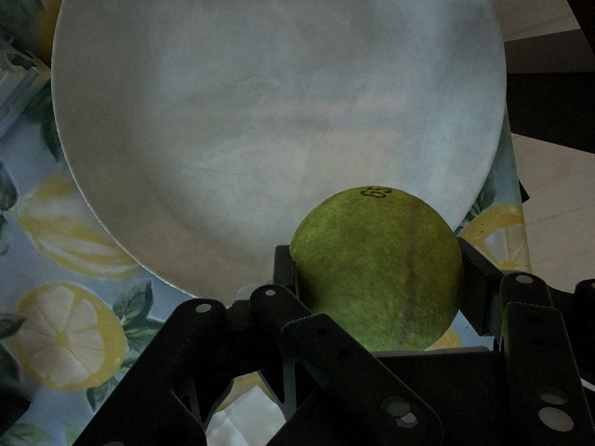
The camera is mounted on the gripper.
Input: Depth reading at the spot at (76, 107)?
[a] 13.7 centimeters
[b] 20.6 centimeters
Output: b
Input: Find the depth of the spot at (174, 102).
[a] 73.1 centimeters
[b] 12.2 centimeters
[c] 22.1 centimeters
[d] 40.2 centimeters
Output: c
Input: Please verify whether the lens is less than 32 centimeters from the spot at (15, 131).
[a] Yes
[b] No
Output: a
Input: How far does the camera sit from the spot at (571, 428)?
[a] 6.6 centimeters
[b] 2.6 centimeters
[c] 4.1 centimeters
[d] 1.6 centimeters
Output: a
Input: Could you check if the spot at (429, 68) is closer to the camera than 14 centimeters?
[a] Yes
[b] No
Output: b
